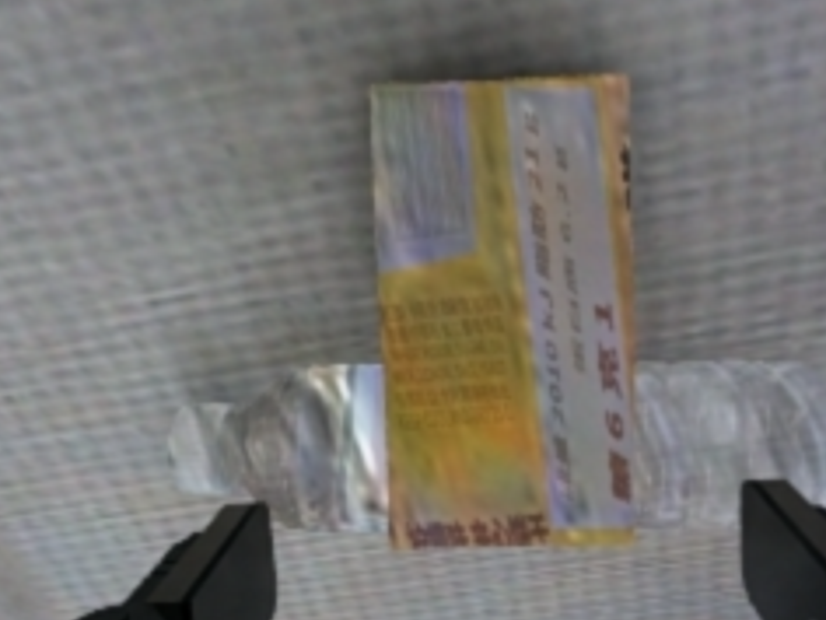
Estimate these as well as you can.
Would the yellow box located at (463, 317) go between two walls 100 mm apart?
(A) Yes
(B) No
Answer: (A)
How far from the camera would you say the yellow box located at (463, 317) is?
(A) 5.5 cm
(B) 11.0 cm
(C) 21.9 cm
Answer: (C)
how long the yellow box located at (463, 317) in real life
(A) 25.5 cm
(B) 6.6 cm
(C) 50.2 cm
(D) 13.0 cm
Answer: (D)
